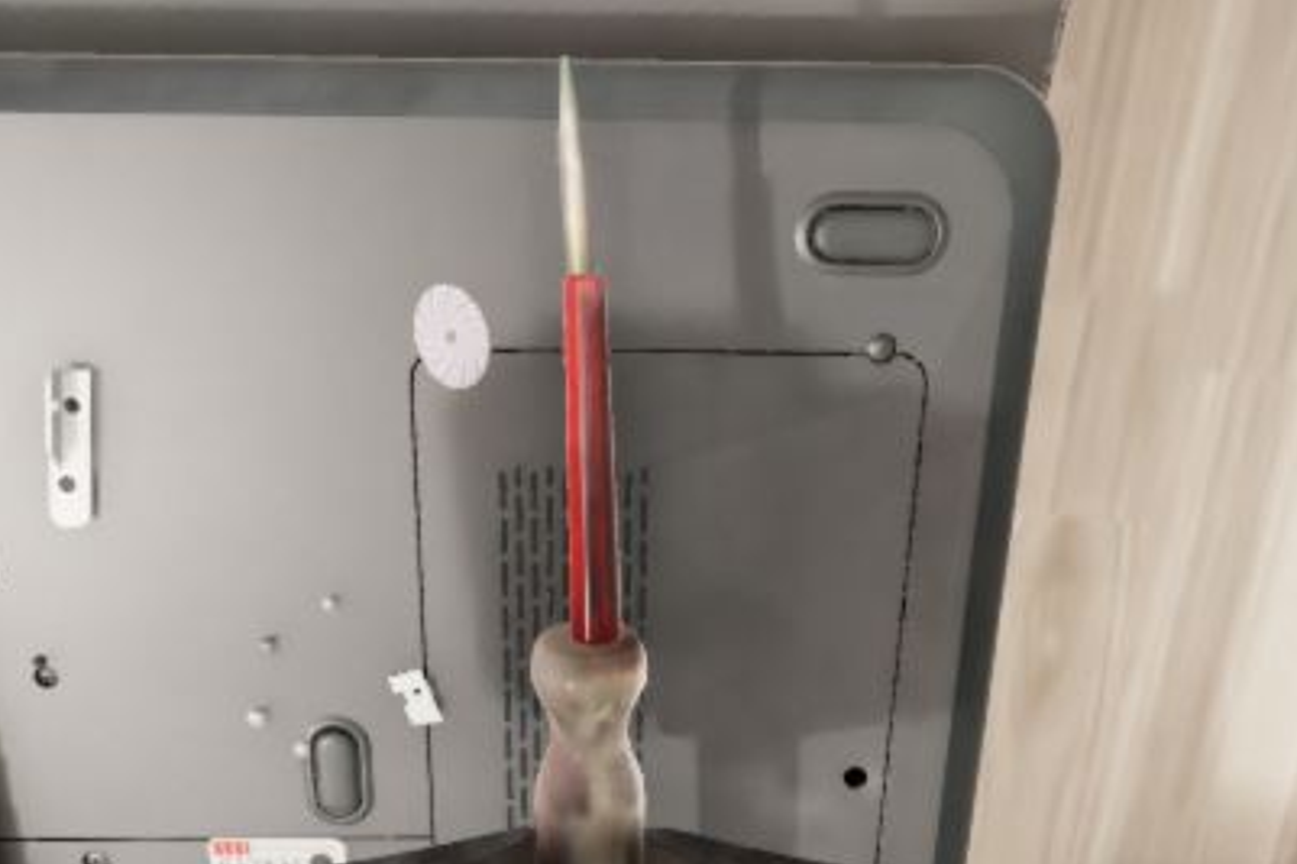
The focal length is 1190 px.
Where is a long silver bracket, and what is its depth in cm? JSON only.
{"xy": [76, 457], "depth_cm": 18.9}
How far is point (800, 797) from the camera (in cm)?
21.3
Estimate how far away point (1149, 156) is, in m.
0.472
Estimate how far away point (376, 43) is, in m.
0.204
